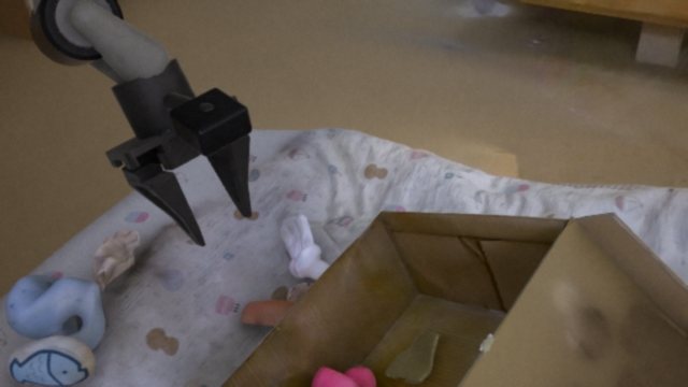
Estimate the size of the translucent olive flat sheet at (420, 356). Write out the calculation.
Physical span: about 4.6 cm
Opposite edges: (402, 377), (439, 335)
Span in the image = sqrt((439 - 402)^2 + (377 - 335)^2) = 56 px
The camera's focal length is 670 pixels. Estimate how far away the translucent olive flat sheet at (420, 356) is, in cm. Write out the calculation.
Distance from the camera = focal length * physical span / span in the image = 670 * 4.6 / 56 = 55.0 cm
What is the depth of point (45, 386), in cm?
56.4
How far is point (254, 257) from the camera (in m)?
0.683
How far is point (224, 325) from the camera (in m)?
0.628
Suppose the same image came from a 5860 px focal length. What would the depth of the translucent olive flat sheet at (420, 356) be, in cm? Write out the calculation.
Distance from the camera = focal length * physical span / span in the image = 5860 * 4.6 / 56 = 481.4 cm
